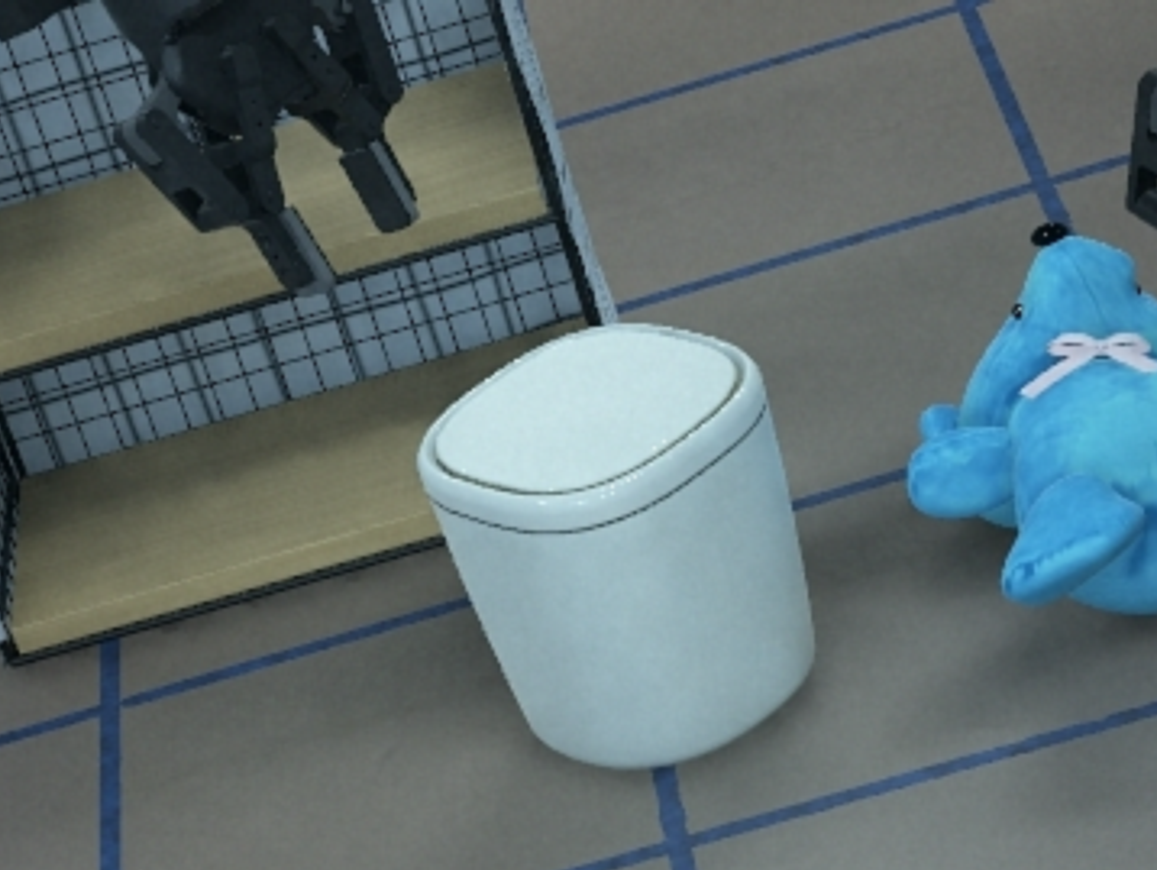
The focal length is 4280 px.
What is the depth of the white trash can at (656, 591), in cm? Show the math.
Actual span ≈ 18.5 cm
Opposite edges: (556, 339), (718, 746)
Span in pixels = √((718 - 556)² + (746 - 339)²) = 438 px
Distance = focal length · actual span / span in pixels = 4280 · 18.5 / 438 = 180.8 cm
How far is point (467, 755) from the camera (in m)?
1.809
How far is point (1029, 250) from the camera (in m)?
2.056
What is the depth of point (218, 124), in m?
1.732
